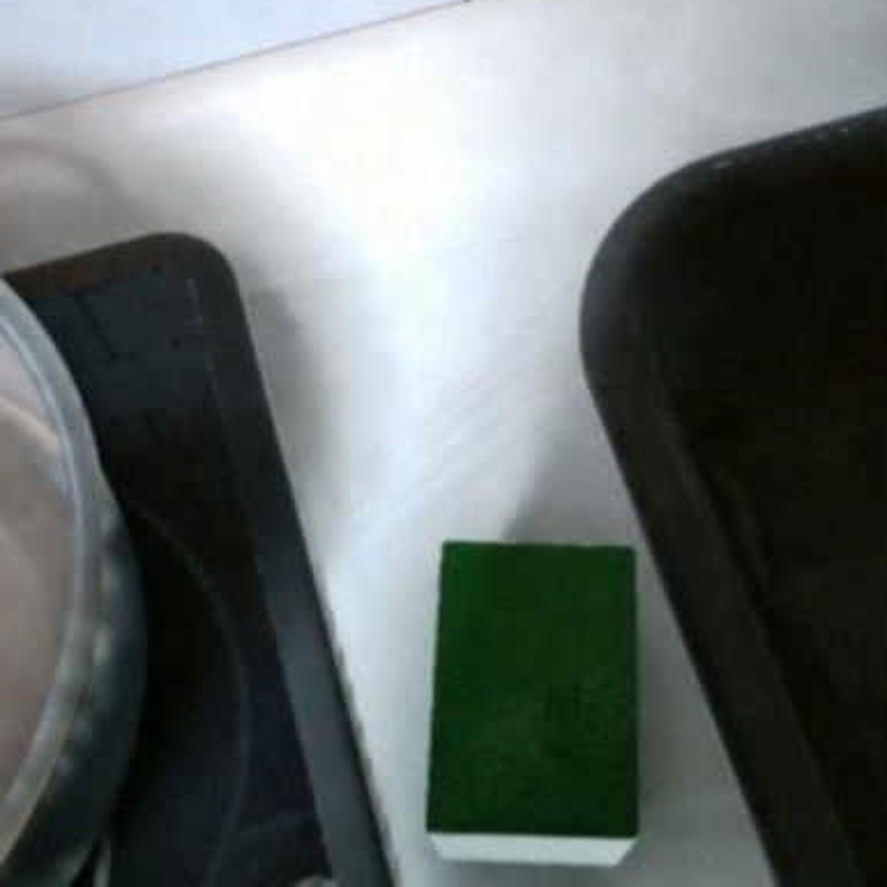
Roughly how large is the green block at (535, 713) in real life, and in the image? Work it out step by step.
Actual size: about 4.3 cm
Edges: (531, 861), (541, 544)
Size in pixels = sqrt((541 - 531)^2 + (861 - 544)^2) = 317 px
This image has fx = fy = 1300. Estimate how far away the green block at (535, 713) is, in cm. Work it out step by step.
Depth = focal length * actual size / size in pixels = 1300 * 4.3 / 317 = 17.6 cm
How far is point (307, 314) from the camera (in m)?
0.230
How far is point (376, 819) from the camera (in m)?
0.193
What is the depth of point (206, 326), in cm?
22.5
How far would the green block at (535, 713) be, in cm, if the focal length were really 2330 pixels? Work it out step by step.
Depth = focal length * actual size / size in pixels = 2330 * 4.3 / 317 = 31.6 cm
